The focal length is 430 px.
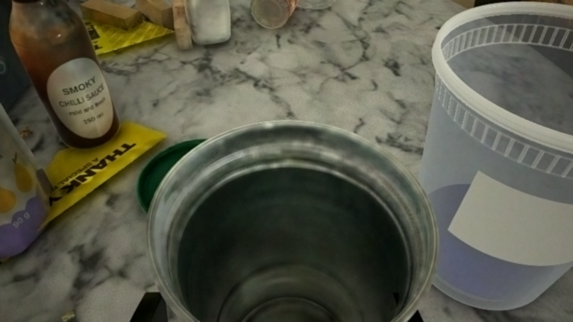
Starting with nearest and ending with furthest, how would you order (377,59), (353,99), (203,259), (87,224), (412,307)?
(412,307) < (203,259) < (87,224) < (353,99) < (377,59)

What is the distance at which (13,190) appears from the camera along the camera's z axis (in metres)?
0.263

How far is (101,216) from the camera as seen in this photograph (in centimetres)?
29.8

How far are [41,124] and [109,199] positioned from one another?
0.394 ft

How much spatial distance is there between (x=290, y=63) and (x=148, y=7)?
0.625ft

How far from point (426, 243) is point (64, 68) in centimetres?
26.8

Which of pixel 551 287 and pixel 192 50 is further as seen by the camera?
pixel 192 50

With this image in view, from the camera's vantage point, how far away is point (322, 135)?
177mm

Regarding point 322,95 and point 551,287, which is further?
point 322,95

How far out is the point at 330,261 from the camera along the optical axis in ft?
0.728

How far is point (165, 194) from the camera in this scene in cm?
15.1

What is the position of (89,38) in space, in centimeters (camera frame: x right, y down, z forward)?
(-14.2, -8.8, 30.6)

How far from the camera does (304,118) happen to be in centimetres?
37.5

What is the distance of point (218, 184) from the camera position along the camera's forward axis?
180mm

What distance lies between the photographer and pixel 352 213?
0.628 ft

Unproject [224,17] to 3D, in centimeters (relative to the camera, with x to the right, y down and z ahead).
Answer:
(-6.4, -14.9, 44.2)

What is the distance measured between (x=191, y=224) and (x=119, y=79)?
0.984 ft
